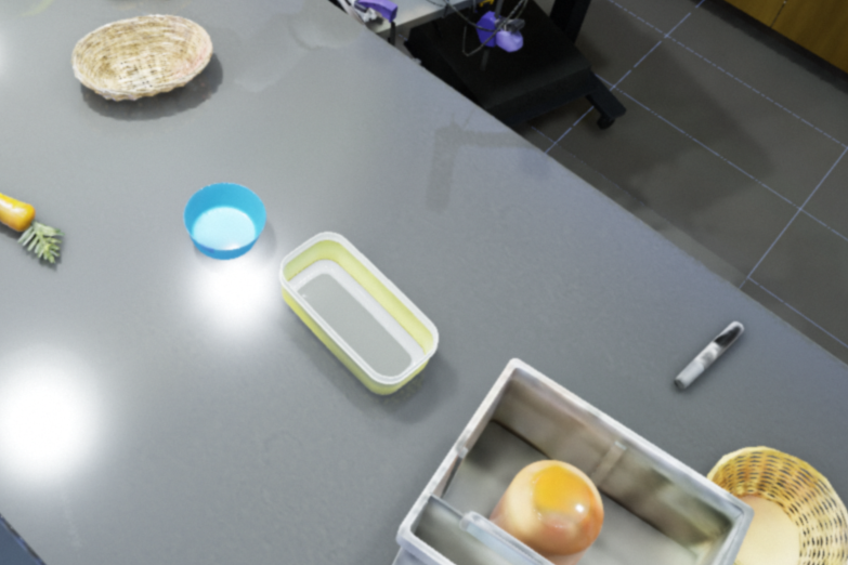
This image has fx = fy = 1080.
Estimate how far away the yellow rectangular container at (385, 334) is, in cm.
151.4
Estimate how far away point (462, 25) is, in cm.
293.4
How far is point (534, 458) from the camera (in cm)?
141.6
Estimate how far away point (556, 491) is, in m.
1.245
